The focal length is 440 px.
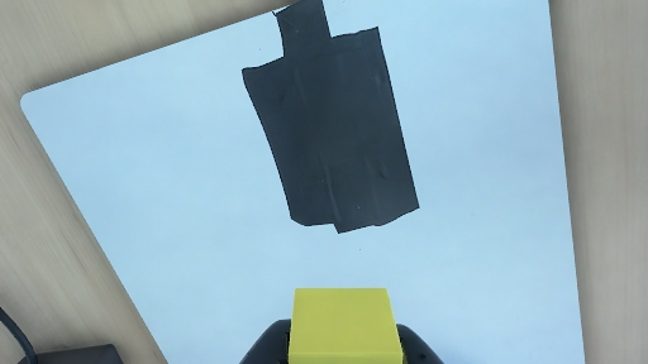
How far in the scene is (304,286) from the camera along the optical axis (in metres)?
0.200

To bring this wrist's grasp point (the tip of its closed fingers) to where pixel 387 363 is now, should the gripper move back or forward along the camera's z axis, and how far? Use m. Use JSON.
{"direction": "back", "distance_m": 0.028}

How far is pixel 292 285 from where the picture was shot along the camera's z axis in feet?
0.658

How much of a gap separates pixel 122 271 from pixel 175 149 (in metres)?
0.071

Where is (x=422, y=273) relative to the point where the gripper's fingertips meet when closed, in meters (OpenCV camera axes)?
(0.042, 0.000, 0.069)

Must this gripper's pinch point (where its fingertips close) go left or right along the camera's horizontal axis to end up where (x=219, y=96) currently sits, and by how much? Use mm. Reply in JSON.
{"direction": "left", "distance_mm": 41}

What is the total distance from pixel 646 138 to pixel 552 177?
0.121ft

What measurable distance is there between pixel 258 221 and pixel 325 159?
4.2cm

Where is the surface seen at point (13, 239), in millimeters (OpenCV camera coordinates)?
(-152, 28, 214)

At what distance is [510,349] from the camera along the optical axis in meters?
0.204

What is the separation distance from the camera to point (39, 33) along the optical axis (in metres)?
0.171

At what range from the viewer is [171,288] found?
20.9 centimetres

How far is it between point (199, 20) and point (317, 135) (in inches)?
2.41

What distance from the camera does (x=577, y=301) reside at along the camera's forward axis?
189 mm

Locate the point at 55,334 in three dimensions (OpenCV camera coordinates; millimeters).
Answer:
(-146, 83, 238)

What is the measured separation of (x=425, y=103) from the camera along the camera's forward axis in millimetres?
161

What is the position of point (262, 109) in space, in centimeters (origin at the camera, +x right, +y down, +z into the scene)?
(-2.4, -2.8, 16.8)

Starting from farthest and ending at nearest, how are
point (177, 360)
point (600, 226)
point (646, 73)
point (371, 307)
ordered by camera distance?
point (177, 360) → point (600, 226) → point (646, 73) → point (371, 307)

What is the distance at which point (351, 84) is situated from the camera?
0.527 feet

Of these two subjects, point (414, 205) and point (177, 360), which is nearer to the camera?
point (414, 205)

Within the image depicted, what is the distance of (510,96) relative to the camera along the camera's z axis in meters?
0.157

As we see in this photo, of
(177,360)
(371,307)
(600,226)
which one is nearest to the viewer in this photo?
(371,307)

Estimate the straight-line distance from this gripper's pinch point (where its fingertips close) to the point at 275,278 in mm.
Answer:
82

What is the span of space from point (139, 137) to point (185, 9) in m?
0.054

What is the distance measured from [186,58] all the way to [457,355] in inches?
7.03

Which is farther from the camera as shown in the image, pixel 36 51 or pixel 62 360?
pixel 62 360

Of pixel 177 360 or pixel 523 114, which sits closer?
pixel 523 114
